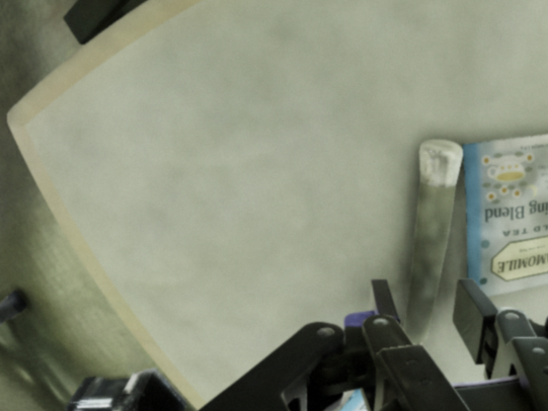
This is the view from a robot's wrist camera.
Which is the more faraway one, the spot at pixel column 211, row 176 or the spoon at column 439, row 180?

spot at pixel column 211, row 176

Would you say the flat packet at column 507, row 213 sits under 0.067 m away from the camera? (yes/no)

No

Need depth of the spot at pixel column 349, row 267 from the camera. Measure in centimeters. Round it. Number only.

17

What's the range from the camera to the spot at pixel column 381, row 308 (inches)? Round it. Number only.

5

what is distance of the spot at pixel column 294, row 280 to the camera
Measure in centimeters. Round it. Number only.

18

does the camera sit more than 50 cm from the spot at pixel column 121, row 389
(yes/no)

Yes

